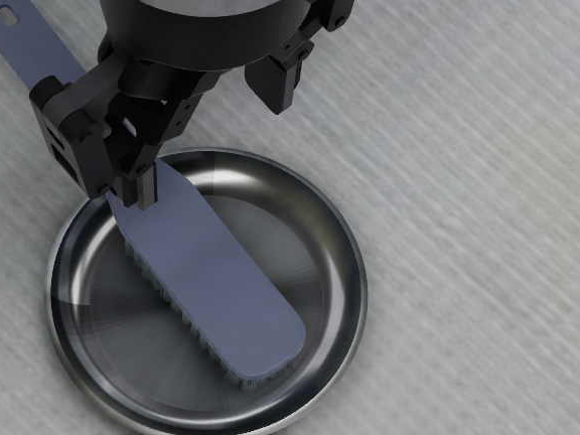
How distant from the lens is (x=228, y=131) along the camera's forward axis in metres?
0.90

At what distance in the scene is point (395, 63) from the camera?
919 millimetres

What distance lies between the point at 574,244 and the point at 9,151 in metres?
0.26

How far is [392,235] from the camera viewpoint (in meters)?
0.88

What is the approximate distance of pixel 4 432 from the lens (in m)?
0.83

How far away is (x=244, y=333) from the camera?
824 millimetres

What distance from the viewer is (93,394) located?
828 millimetres

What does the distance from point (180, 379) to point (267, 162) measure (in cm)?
10.6

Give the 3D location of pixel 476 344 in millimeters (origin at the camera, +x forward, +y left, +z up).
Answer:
(861, -82, -56)

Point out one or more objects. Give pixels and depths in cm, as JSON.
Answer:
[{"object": "grey brush", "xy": [168, 259], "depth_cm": 83.4}]

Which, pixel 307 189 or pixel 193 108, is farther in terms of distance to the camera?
pixel 307 189

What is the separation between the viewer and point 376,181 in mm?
892

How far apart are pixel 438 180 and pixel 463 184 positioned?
0.038 ft

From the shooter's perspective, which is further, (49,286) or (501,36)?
(501,36)

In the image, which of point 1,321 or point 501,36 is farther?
point 501,36

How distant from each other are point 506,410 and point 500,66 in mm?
169

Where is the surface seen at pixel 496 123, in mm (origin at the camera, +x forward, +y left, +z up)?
(908, -95, 43)

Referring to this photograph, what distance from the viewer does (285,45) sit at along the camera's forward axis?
719mm
